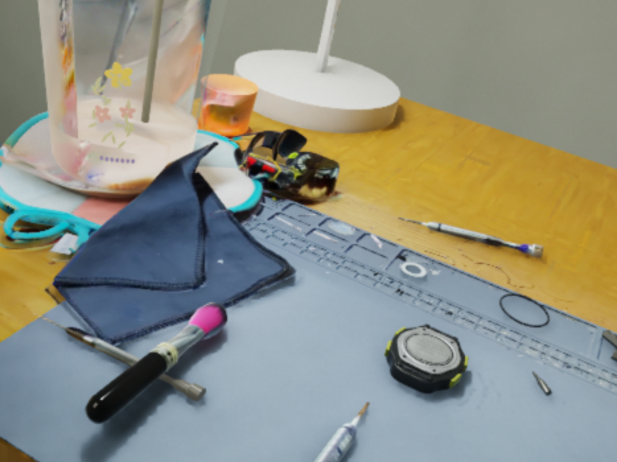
From the camera's viewpoint, the closer of the desk lamp at (336,95) and the dark blue cleaning cloth at (177,230) is the dark blue cleaning cloth.
The distance from the camera to the point at (387,64) is 137.9 cm.
From the lens, the point at (138,288) is about 39.7 cm away.
Measured point to point, the desk lamp at (336,95) and the dark blue cleaning cloth at (177,230) are 29.2 cm apart.
